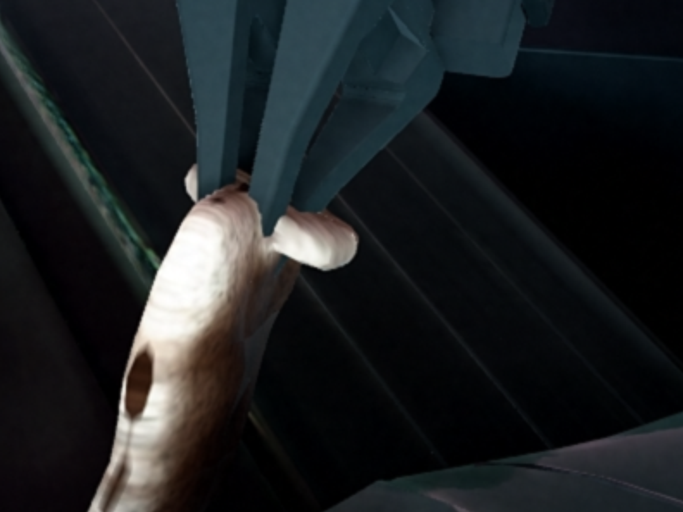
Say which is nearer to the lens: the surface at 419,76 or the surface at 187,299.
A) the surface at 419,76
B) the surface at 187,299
B)
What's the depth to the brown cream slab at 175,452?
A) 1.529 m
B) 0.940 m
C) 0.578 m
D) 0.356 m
D)
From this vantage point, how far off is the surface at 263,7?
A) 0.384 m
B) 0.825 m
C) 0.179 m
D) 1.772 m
A)
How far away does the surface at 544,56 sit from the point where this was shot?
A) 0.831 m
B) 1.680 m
A)
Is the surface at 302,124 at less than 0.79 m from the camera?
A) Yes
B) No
A)
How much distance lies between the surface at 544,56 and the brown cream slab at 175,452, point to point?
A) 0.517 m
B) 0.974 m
A)
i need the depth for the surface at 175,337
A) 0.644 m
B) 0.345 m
B)
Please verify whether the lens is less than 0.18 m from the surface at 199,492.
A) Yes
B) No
B)
